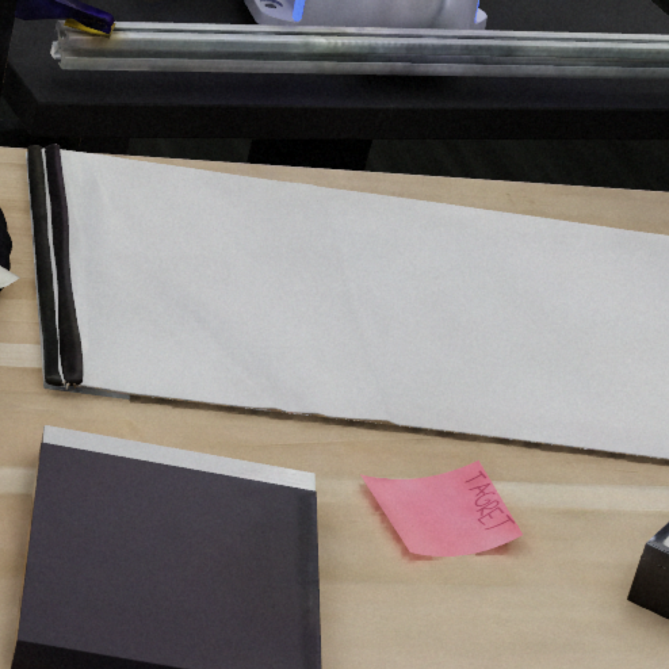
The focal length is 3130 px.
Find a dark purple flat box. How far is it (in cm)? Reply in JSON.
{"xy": [240, 619], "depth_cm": 154.4}
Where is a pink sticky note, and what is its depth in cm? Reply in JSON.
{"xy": [448, 512], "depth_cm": 171.5}
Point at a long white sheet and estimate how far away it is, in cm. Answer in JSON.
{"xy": [446, 286], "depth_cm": 194.5}
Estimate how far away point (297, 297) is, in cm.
189.1
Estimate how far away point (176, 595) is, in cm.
155.2
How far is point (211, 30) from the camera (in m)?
2.116
